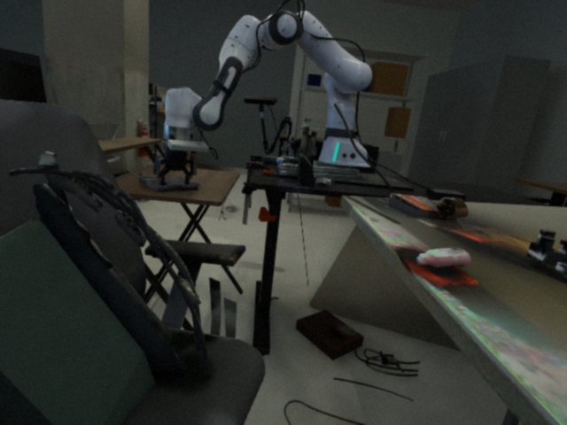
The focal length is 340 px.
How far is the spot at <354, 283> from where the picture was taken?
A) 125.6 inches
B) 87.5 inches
B
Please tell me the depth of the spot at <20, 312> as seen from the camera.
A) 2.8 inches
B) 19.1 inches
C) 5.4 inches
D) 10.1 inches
B
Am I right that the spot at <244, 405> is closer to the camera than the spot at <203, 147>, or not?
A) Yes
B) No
A
